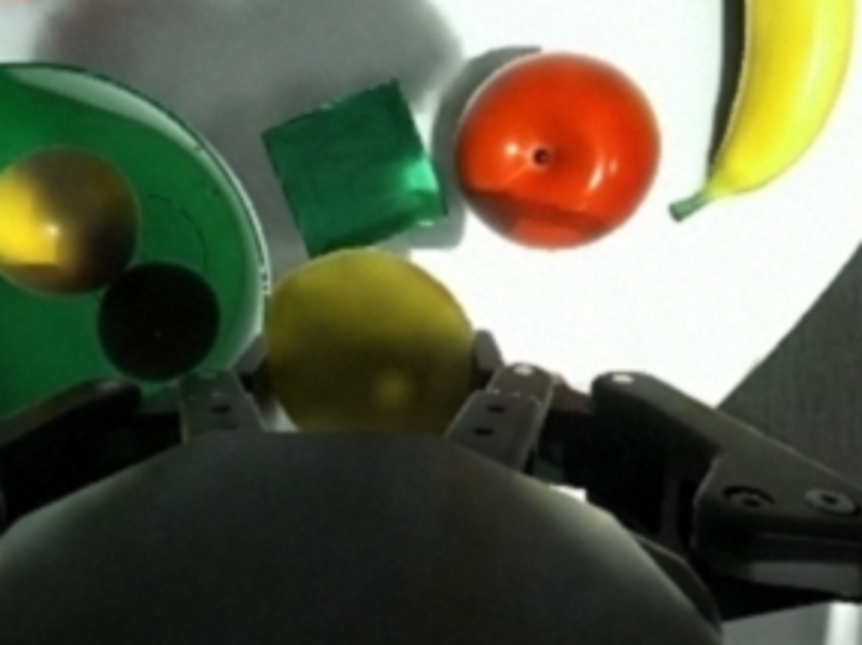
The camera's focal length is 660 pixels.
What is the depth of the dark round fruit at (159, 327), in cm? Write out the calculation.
Physical span ≈ 5.0 cm
Endpoints: (159, 261), (159, 384)
Apparent span = 384 − 261 = 123 px
Depth = focal length × physical span / apparent span = 660 × 5.0 / 123 = 26.8 cm
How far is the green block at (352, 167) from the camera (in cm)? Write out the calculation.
Physical span ≈ 5.4 cm
Endpoints: (328, 105), (383, 242)
Apparent span = √((383 − 328)² + (242 − 105)²) = 148 px
Depth = focal length × physical span / apparent span = 660 × 5.4 / 148 = 24.1 cm
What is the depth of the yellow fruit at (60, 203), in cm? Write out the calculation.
Physical span ≈ 5.9 cm
Endpoints: (60, 144), (60, 296)
Apparent span = 296 − 144 = 152 px
Depth = focal length × physical span / apparent span = 660 × 5.9 / 152 = 25.6 cm
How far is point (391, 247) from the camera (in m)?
0.302
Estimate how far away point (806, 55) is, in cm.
24.6
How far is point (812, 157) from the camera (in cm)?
29.0
